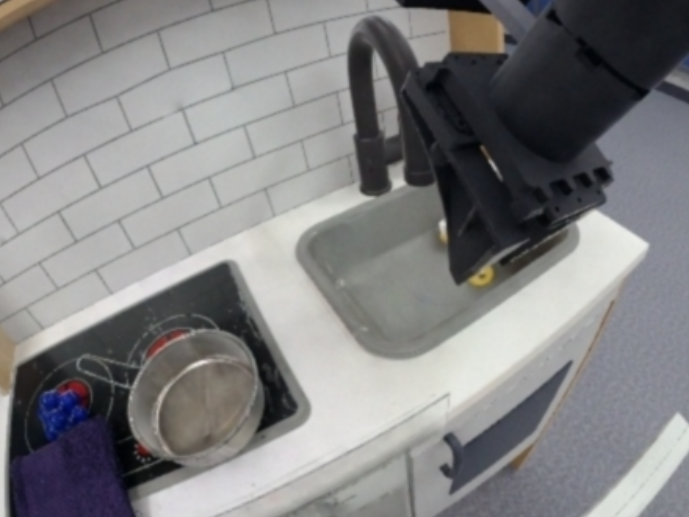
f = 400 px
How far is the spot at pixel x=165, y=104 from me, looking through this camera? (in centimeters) approximately 30.3 cm
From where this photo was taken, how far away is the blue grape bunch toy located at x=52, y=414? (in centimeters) approximately 23.0 cm
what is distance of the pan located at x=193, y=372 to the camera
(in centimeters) approximately 27.7 cm
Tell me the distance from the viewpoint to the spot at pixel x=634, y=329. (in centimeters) approximately 89.7 cm
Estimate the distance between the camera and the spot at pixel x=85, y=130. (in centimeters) approximately 27.8 cm
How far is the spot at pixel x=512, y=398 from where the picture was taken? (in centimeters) approximately 32.3 cm
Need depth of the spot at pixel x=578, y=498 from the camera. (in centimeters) approximately 63.0 cm
